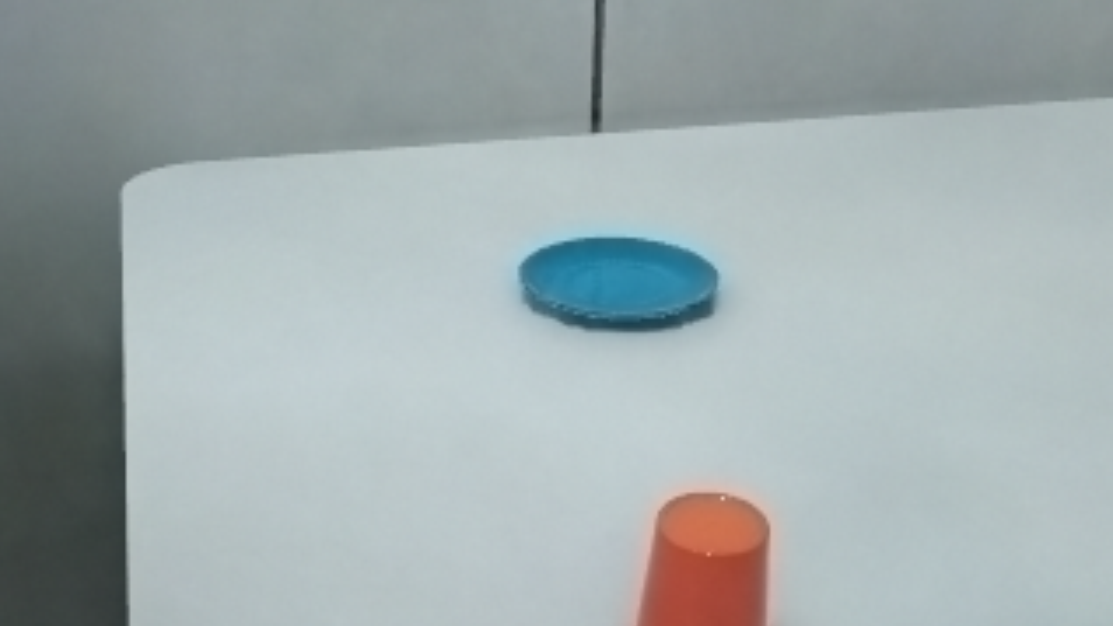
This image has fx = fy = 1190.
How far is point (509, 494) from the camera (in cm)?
43.3
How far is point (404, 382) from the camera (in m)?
0.505
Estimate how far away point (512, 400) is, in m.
0.494
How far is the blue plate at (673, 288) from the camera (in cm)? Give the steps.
Real size ~ 9.9 cm
Edges: (518, 278), (720, 278)
Apparent size = 720 - 518 = 202 px
Depth = focal length * real size / apparent size = 1190 * 9.9 / 202 = 58.3 cm
